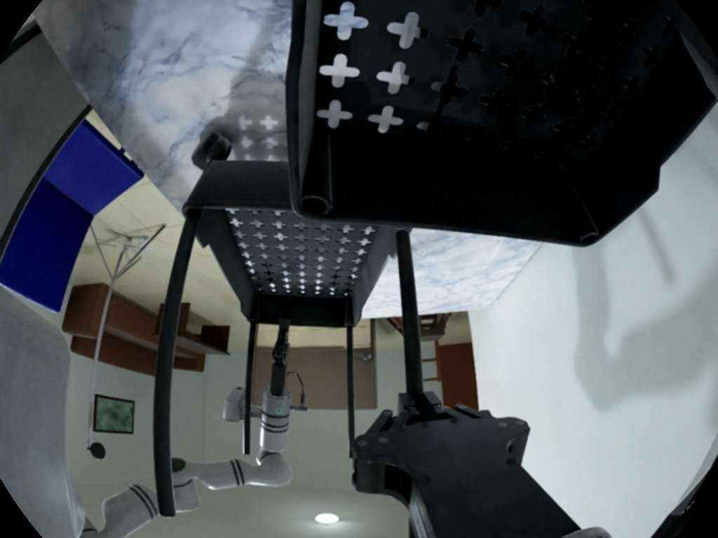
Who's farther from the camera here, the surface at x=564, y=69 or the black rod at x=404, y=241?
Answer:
The black rod at x=404, y=241
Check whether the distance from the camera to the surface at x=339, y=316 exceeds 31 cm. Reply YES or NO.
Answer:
YES
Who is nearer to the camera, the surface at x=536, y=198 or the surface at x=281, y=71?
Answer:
The surface at x=536, y=198
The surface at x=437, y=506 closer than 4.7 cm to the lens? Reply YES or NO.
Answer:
NO
